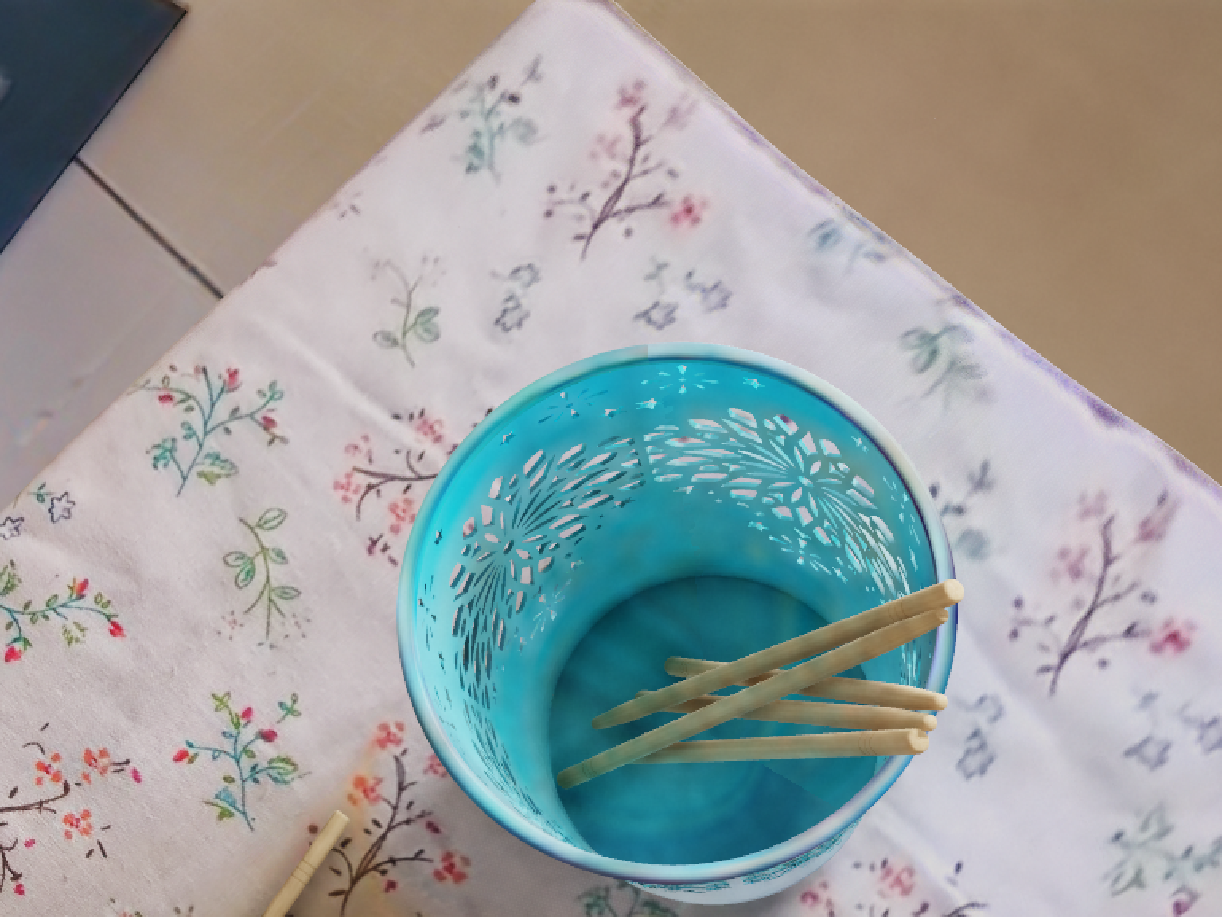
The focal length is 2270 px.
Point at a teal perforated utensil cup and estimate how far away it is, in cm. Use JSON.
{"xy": [718, 591], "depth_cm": 68.8}
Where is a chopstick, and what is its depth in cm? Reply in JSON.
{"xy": [790, 745], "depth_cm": 55.1}
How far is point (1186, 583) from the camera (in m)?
0.663
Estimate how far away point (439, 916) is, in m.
0.674
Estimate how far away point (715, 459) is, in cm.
60.6
